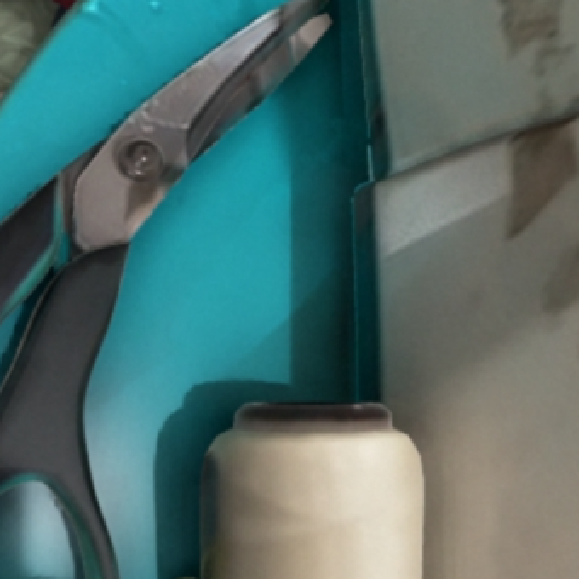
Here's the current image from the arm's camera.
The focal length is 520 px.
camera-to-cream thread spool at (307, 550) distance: 8 cm
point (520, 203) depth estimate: 10 cm
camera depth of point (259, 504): 9 cm
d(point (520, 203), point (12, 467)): 11 cm
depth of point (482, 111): 11 cm
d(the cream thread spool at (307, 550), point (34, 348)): 6 cm
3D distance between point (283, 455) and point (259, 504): 1 cm
